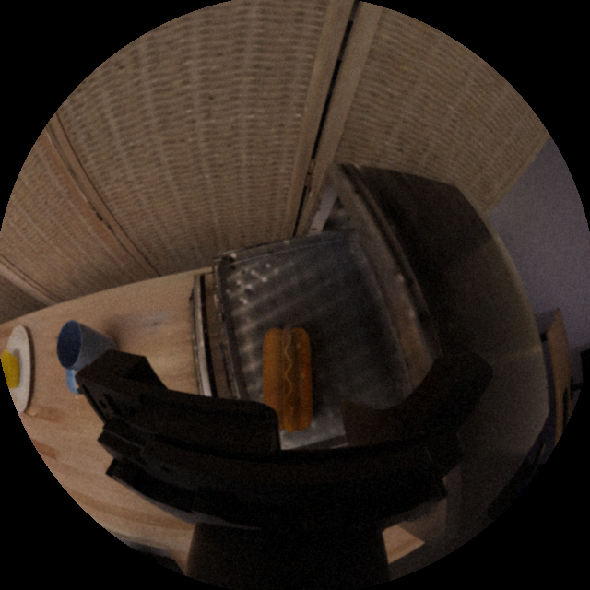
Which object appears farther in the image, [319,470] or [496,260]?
[496,260]

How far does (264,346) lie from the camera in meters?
0.198

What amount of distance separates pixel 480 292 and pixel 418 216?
9.8cm

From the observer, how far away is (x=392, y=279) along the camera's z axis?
140 mm

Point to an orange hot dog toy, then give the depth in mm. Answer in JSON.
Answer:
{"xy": [284, 390], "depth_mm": 174}

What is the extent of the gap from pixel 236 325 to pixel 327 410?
0.137 m

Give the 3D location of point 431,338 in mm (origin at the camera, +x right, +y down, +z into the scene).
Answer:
(94, 30, 119)

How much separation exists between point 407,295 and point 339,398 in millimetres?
133

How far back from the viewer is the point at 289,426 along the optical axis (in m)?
0.160

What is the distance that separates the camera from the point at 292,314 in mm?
233

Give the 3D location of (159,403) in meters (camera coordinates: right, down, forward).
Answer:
(-0.029, 0.023, 0.033)

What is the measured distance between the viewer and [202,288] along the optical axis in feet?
0.985

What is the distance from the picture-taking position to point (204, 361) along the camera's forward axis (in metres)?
0.259

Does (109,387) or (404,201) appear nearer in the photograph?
(109,387)

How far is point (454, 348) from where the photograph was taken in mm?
117

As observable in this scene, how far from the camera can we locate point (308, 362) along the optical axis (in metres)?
0.191

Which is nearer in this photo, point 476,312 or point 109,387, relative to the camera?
point 109,387

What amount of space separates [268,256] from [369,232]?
141mm
